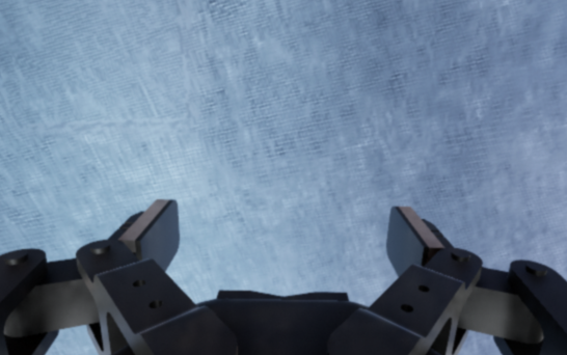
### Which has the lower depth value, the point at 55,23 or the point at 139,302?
point at 139,302

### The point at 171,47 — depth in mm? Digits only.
214

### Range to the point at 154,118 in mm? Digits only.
226

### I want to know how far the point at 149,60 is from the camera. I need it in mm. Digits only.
217

